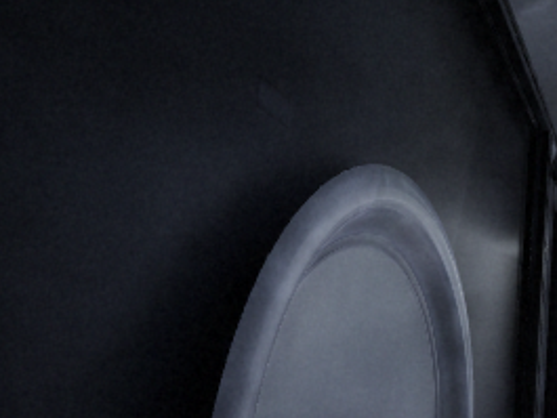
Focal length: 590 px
Query: Give me the range from the camera to the surface at column 236, row 412. Report lengths in mm. Just the number.
Result: 152
Query: Give the 3D distance separating the surface at column 289, row 402 and the surface at column 215, row 307. Report lengths in mm. Just the number.
Result: 54
Query: Of the two, the surface at column 24, row 248 and the surface at column 133, row 61, which is closest to the camera?
Result: surface at column 24, row 248
Query: Give me the depth of the surface at column 192, row 387. Report lengths in mm. Just the number.
Result: 170
Query: Tell me which of the surface at column 215, row 307 and the surface at column 490, row 288 sits nearer to the lens.
Result: surface at column 215, row 307
Query: Find the distance between the surface at column 289, row 402 and the camera. Report lengths in mm. Just the number.
Result: 208
Query: How far apart are the surface at column 236, row 412 and the surface at column 133, row 61 in real space, point to point? Report lengths in mm. Just the number.
Result: 95
